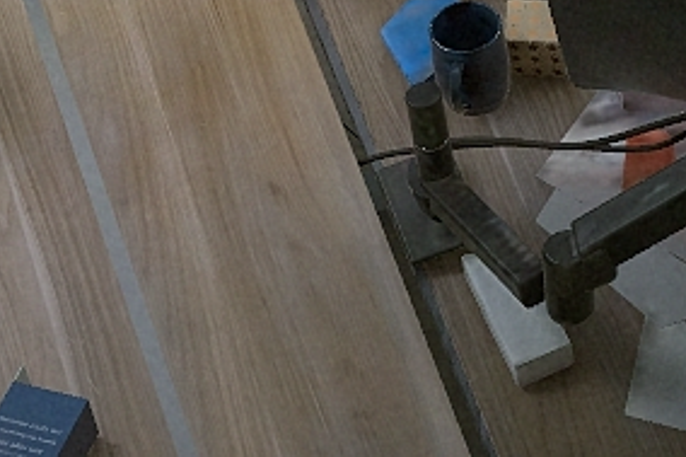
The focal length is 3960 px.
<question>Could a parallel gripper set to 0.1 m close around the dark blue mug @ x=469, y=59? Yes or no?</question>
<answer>yes</answer>
